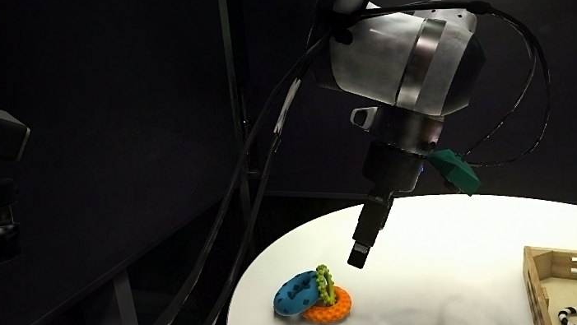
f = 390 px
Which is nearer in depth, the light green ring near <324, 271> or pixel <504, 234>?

The light green ring near <324, 271>

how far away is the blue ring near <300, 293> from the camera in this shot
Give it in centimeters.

Around 62.0 cm

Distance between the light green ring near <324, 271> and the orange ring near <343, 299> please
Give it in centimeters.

Around 5.3 cm

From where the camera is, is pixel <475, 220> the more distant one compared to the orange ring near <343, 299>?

Yes

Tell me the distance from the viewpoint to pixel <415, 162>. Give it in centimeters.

Around 50.2 cm

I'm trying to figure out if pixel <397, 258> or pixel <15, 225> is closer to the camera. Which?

Pixel <15, 225>

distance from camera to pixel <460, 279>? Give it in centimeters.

Around 69.9 cm

